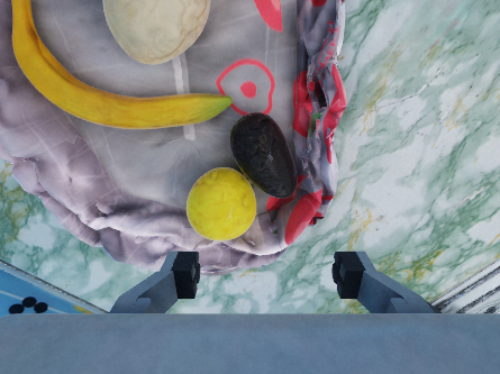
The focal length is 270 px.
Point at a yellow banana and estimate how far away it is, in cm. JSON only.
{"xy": [64, 92], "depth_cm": 22.9}
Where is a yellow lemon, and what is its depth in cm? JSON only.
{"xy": [209, 213], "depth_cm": 24.2}
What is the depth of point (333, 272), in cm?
14.2
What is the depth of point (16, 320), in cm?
8.8
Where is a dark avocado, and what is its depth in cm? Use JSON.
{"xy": [258, 162], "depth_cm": 22.9}
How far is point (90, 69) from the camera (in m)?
0.24
